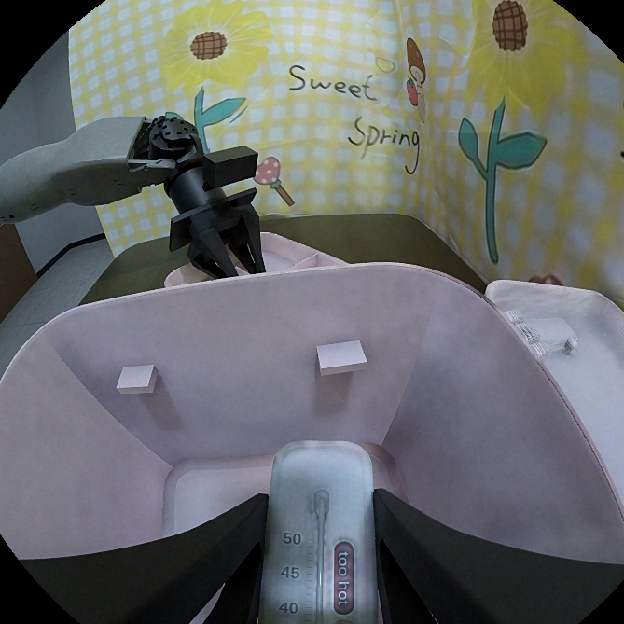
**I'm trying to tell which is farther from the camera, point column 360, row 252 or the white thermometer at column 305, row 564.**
Point column 360, row 252.

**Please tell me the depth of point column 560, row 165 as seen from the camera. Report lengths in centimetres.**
~12.0 cm.

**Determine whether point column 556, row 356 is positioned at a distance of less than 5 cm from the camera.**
No.

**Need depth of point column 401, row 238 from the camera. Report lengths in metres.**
~0.400 m.

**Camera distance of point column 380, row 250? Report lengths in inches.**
~14.4 in.

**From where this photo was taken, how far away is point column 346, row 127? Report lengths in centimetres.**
~39.8 cm.

